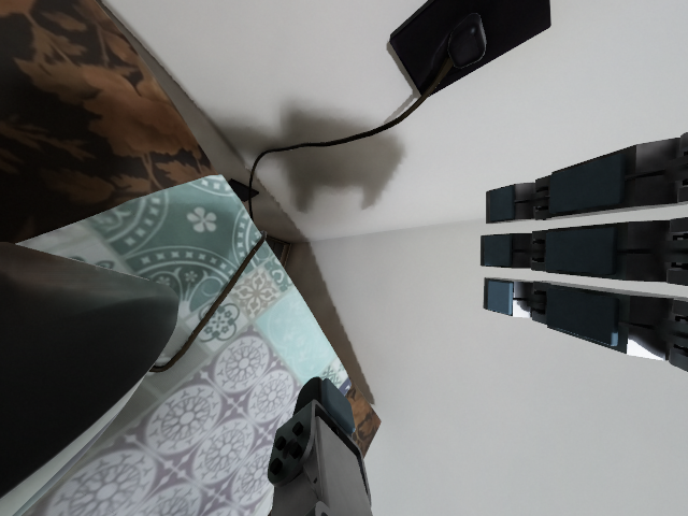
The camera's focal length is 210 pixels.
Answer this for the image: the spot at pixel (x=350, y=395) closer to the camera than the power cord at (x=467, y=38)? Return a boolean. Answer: False
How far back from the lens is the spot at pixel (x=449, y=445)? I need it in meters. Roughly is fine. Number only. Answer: 0.47
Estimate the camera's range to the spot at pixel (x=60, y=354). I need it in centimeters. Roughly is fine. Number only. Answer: 9
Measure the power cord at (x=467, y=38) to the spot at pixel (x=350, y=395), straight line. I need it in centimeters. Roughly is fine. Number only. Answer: 58
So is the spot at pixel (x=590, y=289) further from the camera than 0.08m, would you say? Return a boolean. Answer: True
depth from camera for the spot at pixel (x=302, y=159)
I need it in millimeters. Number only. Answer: 463
